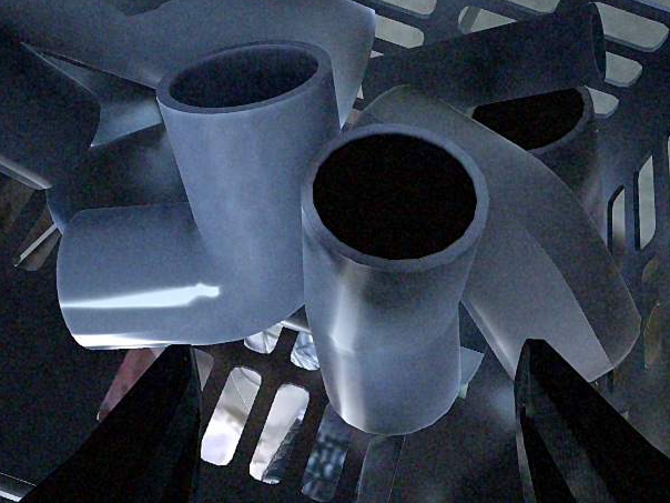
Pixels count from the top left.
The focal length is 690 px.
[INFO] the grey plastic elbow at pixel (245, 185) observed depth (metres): 0.18
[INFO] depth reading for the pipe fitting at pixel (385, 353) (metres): 0.18
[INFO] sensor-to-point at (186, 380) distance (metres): 0.11
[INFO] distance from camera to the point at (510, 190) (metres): 0.19
